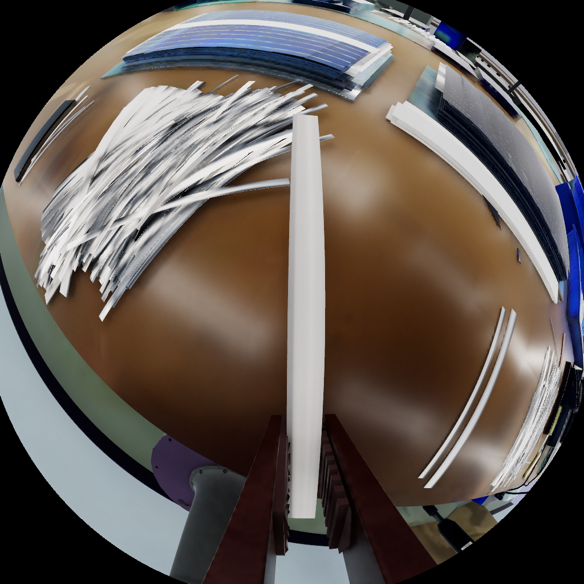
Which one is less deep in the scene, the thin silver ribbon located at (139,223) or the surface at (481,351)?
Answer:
the thin silver ribbon located at (139,223)
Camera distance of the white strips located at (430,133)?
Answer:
roughly 11.6cm
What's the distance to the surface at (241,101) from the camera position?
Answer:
roughly 10.2cm
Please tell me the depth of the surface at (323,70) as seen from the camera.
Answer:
roughly 10.7cm
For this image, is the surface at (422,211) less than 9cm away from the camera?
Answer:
no
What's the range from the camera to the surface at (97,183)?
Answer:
roughly 9.0cm
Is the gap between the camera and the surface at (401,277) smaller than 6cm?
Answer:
no
